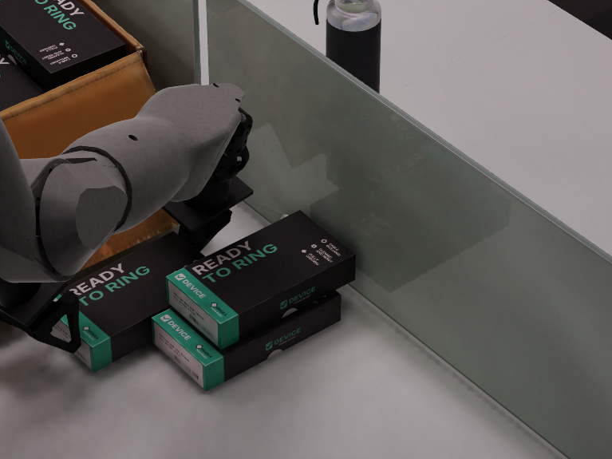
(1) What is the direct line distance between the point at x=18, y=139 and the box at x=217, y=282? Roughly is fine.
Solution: approx. 0.3 metres
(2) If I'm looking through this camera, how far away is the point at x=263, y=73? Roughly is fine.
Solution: approx. 2.6 metres
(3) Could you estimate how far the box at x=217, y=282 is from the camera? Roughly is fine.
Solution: approx. 2.5 metres
